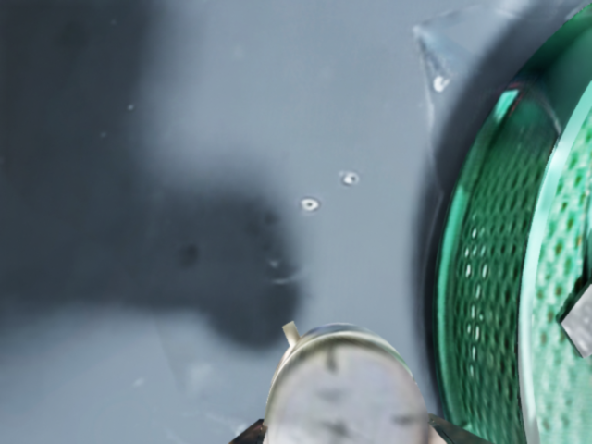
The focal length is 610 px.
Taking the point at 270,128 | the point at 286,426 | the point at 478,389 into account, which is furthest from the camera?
the point at 270,128

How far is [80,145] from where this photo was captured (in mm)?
204

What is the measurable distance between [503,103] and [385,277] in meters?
0.07

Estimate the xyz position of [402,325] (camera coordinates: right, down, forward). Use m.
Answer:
(0.037, 0.035, 0.209)

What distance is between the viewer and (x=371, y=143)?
0.691ft

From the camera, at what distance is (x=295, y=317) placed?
20.7 centimetres

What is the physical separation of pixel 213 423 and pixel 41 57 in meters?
0.14

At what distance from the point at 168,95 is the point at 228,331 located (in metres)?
0.08

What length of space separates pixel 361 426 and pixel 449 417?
0.09 meters

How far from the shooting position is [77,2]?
0.675 feet

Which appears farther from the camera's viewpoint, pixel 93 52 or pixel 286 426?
pixel 93 52

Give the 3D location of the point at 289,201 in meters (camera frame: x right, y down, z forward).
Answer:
(-0.002, -0.007, 0.208)

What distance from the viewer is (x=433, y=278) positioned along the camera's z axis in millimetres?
210

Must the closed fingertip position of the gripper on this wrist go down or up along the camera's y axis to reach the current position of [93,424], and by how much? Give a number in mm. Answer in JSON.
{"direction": "down", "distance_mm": 21}

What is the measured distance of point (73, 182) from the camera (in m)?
0.20

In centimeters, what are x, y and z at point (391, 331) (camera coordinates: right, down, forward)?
(3.3, 3.7, 20.9)

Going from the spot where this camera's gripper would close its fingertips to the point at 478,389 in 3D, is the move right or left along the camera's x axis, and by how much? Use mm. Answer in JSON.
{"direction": "right", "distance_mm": 45}

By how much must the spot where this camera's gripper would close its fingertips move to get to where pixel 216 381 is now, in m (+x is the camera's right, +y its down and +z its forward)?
(-0.037, 0.008, 0.071)

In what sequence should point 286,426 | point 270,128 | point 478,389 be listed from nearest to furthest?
point 286,426
point 478,389
point 270,128

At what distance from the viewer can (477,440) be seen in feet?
0.35

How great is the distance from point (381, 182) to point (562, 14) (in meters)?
0.09

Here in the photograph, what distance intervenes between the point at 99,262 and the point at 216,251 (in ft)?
0.13

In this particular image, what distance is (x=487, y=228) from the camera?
0.19 meters

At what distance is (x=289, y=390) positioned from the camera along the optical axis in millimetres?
123

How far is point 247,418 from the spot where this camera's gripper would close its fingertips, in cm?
7.9

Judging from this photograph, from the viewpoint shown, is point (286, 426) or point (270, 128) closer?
point (286, 426)

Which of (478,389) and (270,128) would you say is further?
(270,128)
